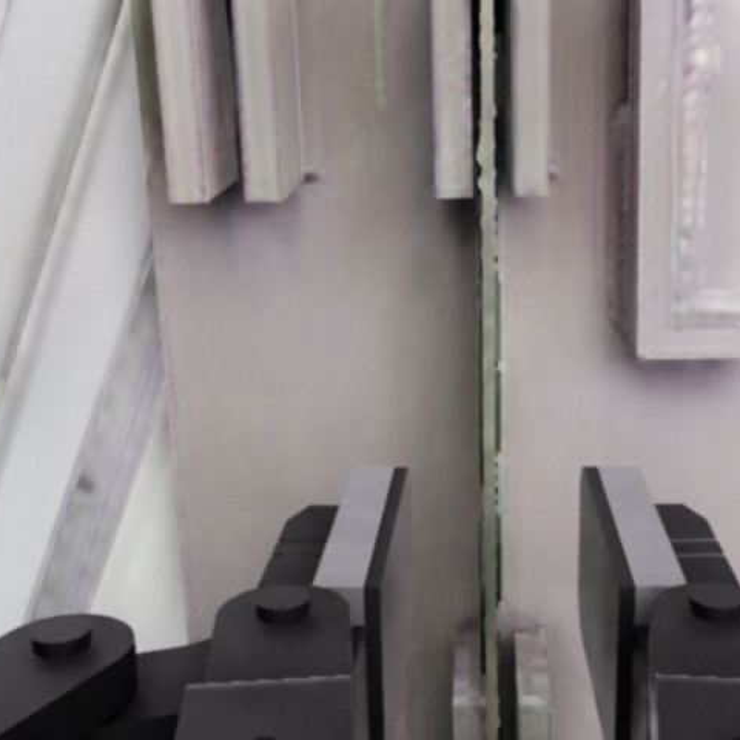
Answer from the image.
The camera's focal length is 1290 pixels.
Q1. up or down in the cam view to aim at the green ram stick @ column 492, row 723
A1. down

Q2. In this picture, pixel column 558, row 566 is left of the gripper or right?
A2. right

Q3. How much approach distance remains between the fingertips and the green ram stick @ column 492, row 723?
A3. 24 mm

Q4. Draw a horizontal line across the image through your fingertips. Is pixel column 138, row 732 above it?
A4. no

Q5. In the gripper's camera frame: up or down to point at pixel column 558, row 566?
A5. down

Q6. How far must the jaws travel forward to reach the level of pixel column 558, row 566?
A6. 54 mm

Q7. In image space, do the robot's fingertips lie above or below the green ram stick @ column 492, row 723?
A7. above

